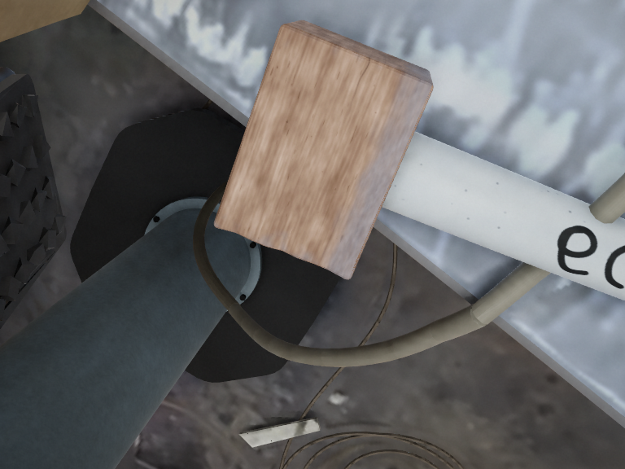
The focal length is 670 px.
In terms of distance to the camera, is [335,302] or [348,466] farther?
[348,466]

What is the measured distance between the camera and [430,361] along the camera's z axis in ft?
3.891

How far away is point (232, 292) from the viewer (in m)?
1.035

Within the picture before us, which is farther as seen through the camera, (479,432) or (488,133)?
(479,432)

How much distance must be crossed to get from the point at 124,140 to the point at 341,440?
0.670 m

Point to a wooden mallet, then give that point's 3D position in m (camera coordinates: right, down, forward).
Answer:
(339, 138), at (0.011, -0.038, 0.266)

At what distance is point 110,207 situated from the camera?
45.61 inches

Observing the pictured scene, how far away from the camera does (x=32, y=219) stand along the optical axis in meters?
0.087

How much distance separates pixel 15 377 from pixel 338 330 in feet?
2.206

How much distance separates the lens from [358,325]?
3.902 ft

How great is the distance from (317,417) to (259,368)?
15.9 cm

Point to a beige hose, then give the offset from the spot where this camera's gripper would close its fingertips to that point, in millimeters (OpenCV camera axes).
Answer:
[463,322], offset (69, 53, 237)

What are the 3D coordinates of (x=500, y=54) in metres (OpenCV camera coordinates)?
(0.082, -0.079, 0.293)

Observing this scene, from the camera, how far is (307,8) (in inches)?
11.88

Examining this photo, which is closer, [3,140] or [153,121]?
[3,140]

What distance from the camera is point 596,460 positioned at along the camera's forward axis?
119.0 cm

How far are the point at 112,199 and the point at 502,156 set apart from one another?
950 mm

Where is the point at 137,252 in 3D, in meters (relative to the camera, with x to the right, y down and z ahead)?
(-0.239, 0.025, 0.915)

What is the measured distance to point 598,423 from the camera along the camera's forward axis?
116.7 centimetres
